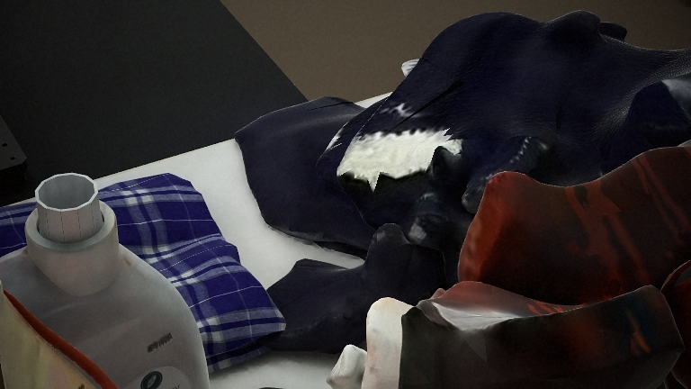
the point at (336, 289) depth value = 1.34 m
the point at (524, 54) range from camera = 1.45 m
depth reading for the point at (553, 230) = 1.11 m
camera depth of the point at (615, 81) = 1.45 m
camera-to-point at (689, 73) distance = 1.36 m
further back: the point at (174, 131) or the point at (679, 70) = The point at (174, 131)
